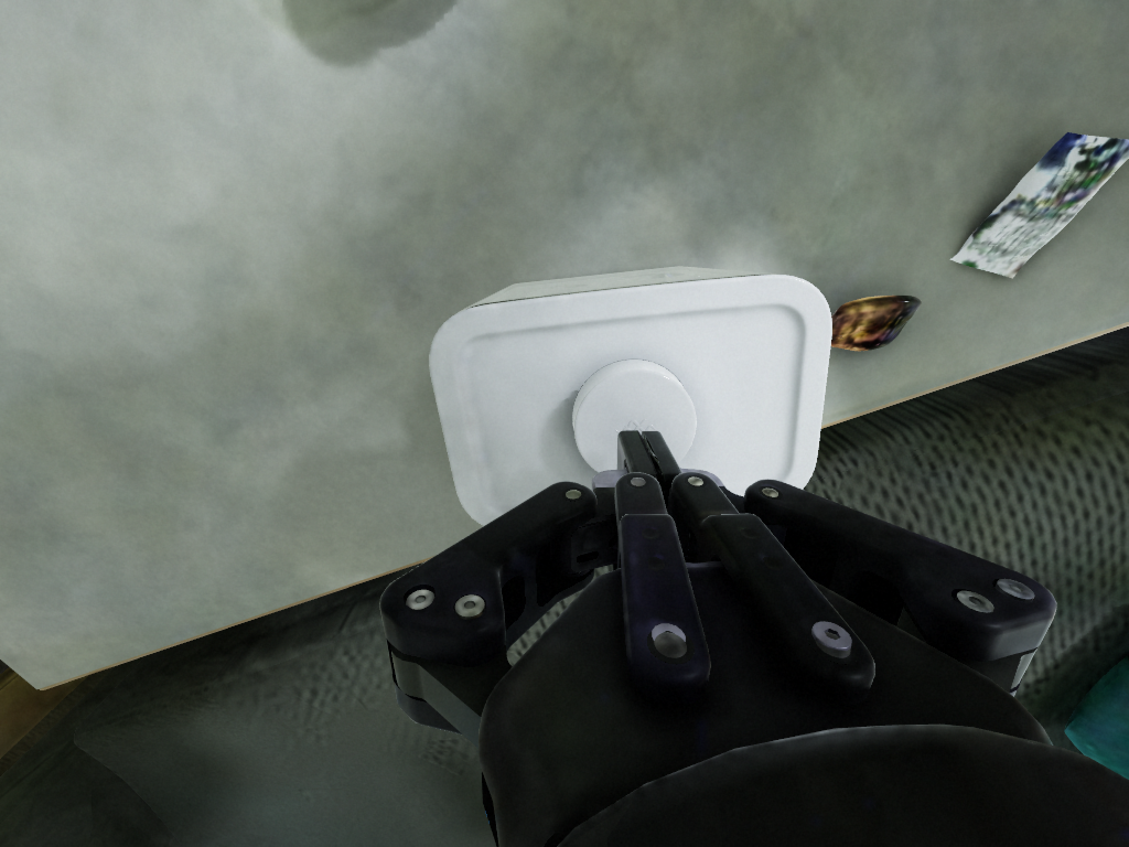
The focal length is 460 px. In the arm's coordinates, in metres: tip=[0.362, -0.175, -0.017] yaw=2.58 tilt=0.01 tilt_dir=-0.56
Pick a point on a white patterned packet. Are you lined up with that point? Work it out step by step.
White patterned packet: at (1008, 234)
Where the gripper would land: (631, 435)
Error right in the picture ≈ 0.269 m
Error up in the picture ≈ 0.074 m
Picture right, in the arm's axes = (cos(yaw), sin(yaw)) = (cos(2.58), sin(2.58)) = (-0.846, 0.533)
Picture up, in the arm's axes = (-sin(yaw), cos(yaw)) = (-0.533, -0.846)
Move = error right × picture right + error up × picture up = 0.269 × (-0.846, 0.533) + 0.074 × (-0.533, -0.846) = (-0.267, 0.081) m
New position = tip + move = (0.362, -0.175) + (-0.267, 0.081) = (0.095, -0.094) m
Distance to move = √((-0.267)² + 0.081²) = 0.279 m
Lined up (within 0.02 m)? 0.279 ≥ 0.02, so no
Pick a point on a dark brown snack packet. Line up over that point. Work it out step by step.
Dark brown snack packet: at (872, 322)
Where the gripper would land: (631, 435)
Error right in the picture ≈ 0.177 m
Error up in the picture ≈ 0.021 m
Picture right, in the arm's axes = (cos(yaw), sin(yaw)) = (cos(2.58), sin(2.58)) = (-0.846, 0.533)
Picture up, in the arm's axes = (-sin(yaw), cos(yaw)) = (-0.533, -0.846)
Move = error right × picture right + error up × picture up = 0.177 × (-0.846, 0.533) + 0.021 × (-0.533, -0.846) = (-0.161, 0.077) m
New position = tip + move = (0.362, -0.175) + (-0.161, 0.077) = (0.201, -0.098) m
Distance to move = √((-0.161)² + 0.077²) = 0.178 m
Already lined up (within 0.02 m)? 0.178 ≥ 0.02, so no
